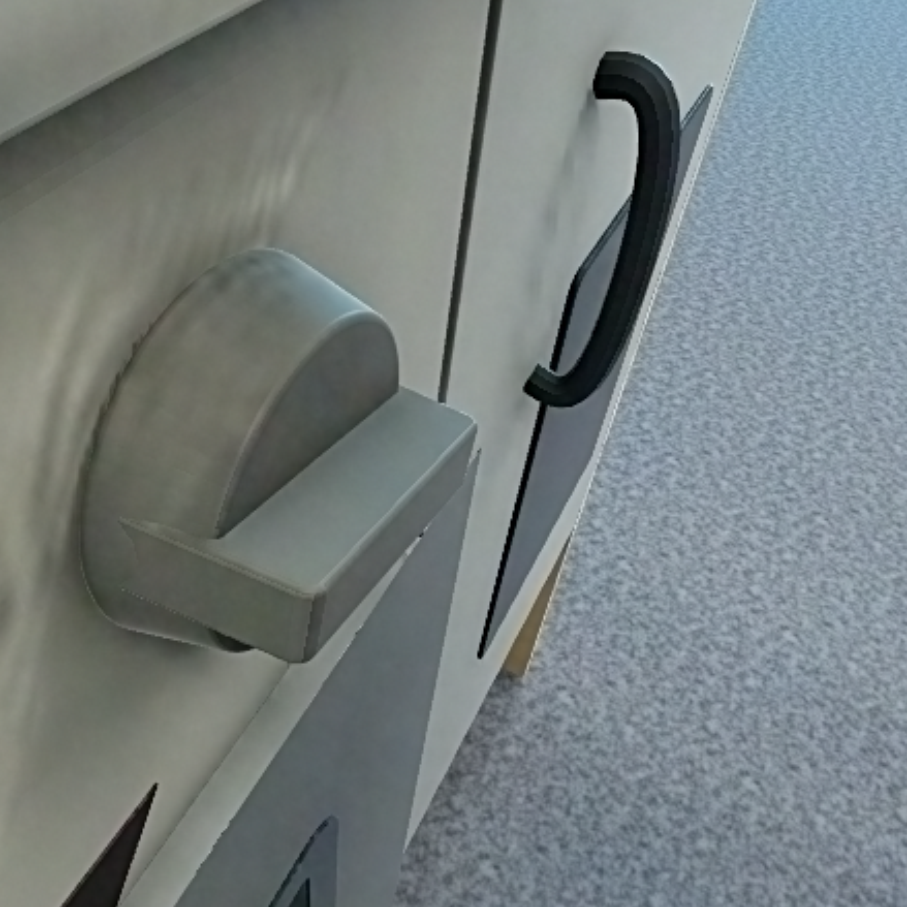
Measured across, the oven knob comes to 40 mm.
